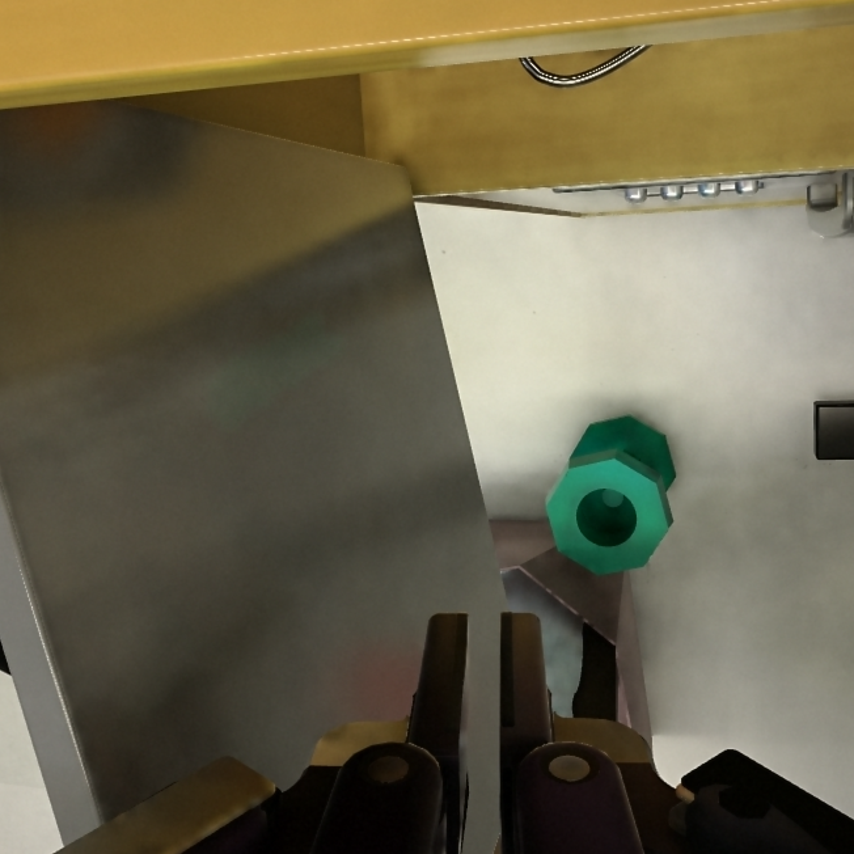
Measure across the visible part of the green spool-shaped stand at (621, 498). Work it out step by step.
Real span ≈ 12.5 cm
Edges: (566, 465), (669, 527)
Span in pixels = √((669 - 566)² + (527 - 465)²) = 120 px
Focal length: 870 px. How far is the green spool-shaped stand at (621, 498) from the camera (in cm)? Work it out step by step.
Depth = focal length × real span / span in pixels = 870 × 12.5 / 120 = 90.6 cm
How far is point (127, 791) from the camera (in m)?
0.146
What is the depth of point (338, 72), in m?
0.104
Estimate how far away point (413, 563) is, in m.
0.284
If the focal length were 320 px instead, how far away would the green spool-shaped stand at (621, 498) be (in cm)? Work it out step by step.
Depth = focal length × real span / span in pixels = 320 × 12.5 / 120 = 33.3 cm
